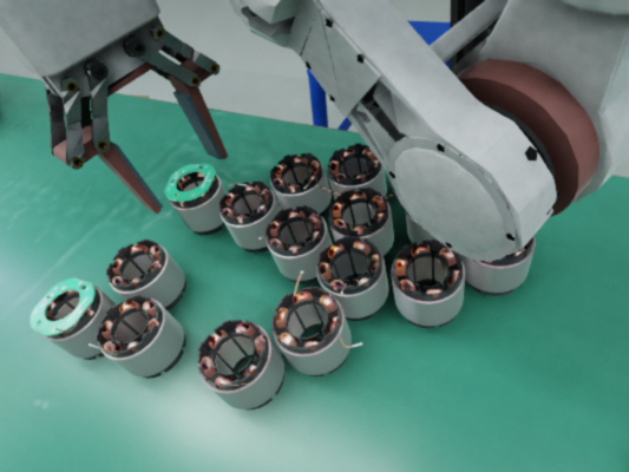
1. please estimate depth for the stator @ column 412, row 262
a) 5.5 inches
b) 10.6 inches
b) 10.6 inches
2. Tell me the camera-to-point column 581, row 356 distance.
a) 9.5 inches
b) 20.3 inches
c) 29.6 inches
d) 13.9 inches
a) 9.5 inches
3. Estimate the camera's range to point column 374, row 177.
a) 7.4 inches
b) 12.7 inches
b) 12.7 inches
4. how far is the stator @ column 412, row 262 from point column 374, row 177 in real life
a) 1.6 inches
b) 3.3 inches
b) 3.3 inches
